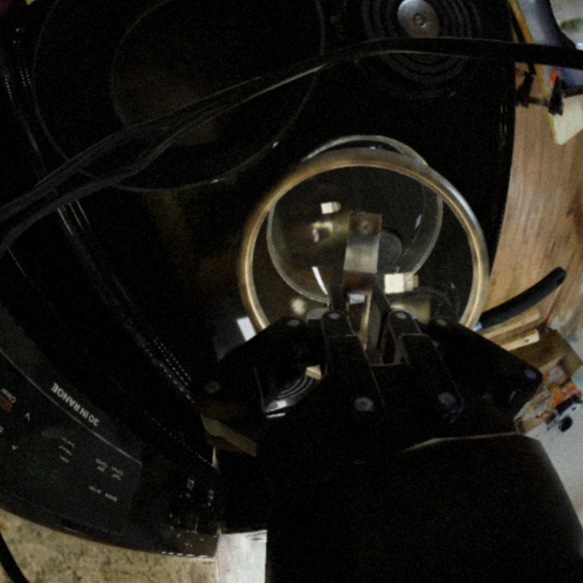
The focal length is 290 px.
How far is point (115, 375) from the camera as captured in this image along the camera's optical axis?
309 mm

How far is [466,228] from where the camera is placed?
0.500 feet

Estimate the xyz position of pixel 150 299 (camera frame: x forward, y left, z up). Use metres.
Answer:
(0.352, 0.184, -0.009)

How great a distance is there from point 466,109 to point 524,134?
1550 mm

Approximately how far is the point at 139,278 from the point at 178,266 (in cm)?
5.5

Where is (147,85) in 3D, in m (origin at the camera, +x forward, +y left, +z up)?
(0.193, 0.129, 0.185)

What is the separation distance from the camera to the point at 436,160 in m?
0.297

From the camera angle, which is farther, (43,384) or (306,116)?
(306,116)

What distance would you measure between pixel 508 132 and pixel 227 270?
16.18 inches

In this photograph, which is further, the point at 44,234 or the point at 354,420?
the point at 44,234

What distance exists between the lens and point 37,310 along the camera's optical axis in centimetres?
19.5

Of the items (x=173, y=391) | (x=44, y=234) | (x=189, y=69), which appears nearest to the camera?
(x=189, y=69)

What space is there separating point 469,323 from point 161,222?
12.12 inches

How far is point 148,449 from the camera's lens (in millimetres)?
284

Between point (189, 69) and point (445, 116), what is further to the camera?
point (445, 116)

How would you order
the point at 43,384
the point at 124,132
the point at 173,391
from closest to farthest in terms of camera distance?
the point at 124,132 < the point at 43,384 < the point at 173,391

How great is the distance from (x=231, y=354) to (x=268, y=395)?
0.024 metres

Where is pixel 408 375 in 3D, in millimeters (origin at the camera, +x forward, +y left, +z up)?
(92, -40, -29)

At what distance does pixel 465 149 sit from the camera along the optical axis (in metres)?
0.289

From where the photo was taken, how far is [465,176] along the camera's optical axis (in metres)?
0.312

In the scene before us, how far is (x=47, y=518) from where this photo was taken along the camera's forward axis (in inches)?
5.01

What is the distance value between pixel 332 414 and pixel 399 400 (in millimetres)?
22

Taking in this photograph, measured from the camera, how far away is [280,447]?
6.8 cm
